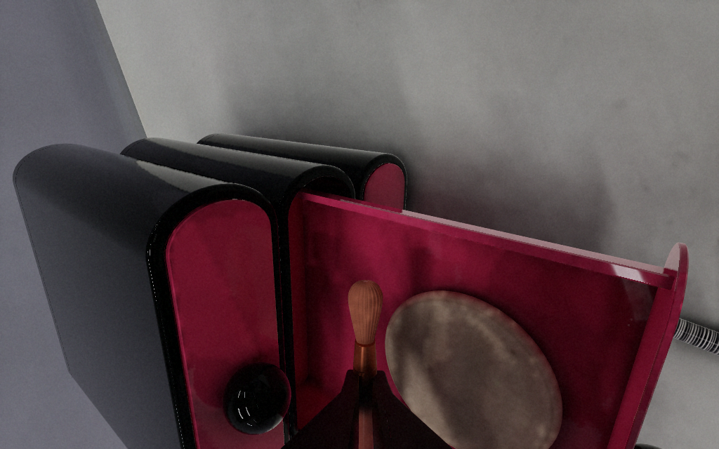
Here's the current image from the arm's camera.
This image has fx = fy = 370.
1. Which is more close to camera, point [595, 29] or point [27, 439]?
Point [595, 29].
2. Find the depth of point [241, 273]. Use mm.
165 millimetres.
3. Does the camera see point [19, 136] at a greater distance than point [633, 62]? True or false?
True.
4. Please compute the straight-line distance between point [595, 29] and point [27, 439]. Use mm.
606 millimetres.
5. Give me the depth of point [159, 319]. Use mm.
142 millimetres.
